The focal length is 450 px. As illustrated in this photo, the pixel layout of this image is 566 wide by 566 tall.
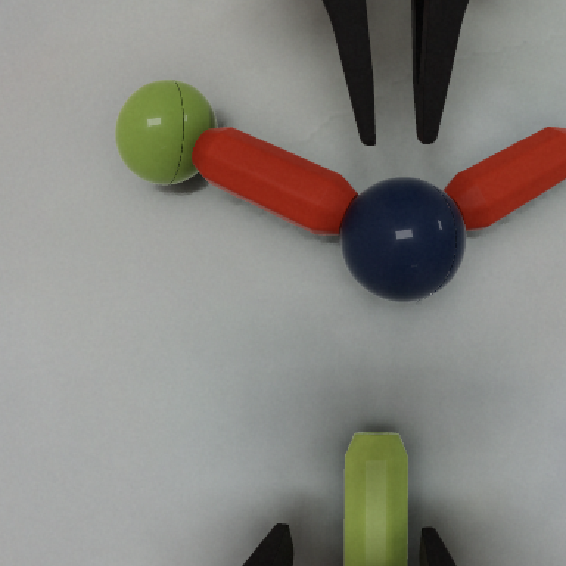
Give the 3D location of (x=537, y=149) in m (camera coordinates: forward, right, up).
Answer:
(0.111, 0.073, 0.038)

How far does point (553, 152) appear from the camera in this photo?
0.363 ft

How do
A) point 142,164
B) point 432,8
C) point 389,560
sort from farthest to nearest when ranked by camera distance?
1. point 142,164
2. point 389,560
3. point 432,8

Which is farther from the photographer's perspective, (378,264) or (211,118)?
(211,118)

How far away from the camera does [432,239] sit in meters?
0.102

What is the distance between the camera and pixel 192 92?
130 mm

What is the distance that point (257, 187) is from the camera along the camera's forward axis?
0.122 meters

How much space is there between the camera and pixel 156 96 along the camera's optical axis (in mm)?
124

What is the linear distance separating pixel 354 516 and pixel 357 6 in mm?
126

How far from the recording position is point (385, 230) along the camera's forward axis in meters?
0.104

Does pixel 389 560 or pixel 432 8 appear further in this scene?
pixel 389 560

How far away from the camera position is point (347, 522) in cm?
11.4

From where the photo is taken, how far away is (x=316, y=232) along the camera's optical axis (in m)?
0.124

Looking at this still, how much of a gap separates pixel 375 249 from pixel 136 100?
8.5cm

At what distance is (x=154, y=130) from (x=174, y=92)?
14 millimetres

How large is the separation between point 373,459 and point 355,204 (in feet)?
0.225

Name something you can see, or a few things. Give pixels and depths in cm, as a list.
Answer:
- dark blue ball [414,229]: 10.2 cm
- red stick [500,189]: 11.0 cm
- green ball [158,121]: 12.3 cm
- yellow-green stick [367,491]: 11.1 cm

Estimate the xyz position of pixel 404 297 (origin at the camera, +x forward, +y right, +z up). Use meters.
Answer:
(0.111, 0.031, -0.004)
